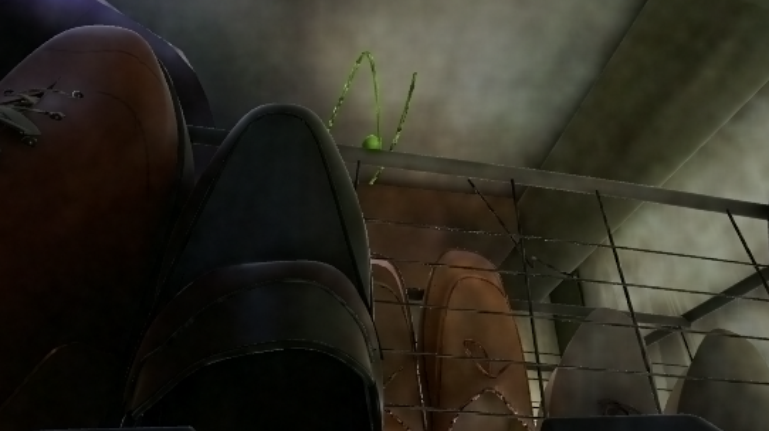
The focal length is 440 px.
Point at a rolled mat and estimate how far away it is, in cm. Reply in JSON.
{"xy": [677, 102], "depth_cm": 44.9}
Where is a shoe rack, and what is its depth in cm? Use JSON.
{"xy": [739, 206], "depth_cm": 33.9}
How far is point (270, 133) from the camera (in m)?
0.243
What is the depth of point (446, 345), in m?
0.394
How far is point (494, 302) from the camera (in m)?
0.430
